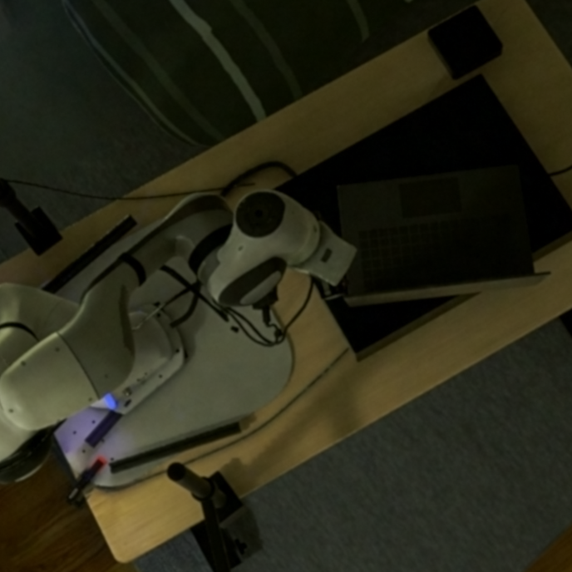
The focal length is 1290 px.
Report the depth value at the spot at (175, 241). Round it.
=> about 1.8 metres
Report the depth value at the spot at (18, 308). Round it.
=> about 2.1 metres
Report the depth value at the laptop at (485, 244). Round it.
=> about 2.3 metres
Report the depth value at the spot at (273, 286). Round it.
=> about 1.8 metres
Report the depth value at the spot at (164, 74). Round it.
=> about 3.3 metres
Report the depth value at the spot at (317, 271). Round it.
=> about 1.9 metres
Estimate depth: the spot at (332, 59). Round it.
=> about 3.3 metres
